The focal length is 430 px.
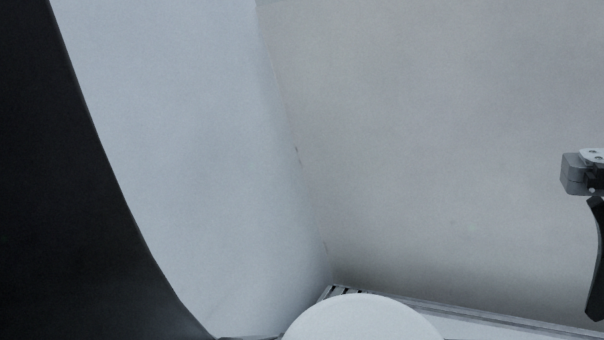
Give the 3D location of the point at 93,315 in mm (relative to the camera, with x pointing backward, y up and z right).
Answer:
(-22, -7, -10)

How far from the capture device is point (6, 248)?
16 mm

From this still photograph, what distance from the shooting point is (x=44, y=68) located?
1.8cm

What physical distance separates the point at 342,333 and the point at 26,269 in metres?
0.09

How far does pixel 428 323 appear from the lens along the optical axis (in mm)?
95

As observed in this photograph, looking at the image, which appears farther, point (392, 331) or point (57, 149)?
point (392, 331)

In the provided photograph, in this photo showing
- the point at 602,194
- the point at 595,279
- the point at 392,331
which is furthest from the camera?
the point at 595,279

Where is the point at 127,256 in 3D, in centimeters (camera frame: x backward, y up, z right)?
(-2.5, -0.5, -1.0)

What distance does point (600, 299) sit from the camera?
40.6cm

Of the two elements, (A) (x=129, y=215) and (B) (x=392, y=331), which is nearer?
(A) (x=129, y=215)

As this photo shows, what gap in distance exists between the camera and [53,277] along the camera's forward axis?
0.062 ft

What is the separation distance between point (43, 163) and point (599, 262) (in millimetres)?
489

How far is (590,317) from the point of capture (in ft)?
1.36

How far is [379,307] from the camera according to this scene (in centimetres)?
9.8

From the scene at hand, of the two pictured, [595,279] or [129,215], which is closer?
[129,215]

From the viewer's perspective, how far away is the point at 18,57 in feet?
0.05

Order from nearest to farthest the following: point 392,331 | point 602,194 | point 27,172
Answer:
1. point 27,172
2. point 392,331
3. point 602,194

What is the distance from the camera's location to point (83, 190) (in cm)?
2.1

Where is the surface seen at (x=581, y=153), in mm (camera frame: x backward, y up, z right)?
(-350, 14, 229)
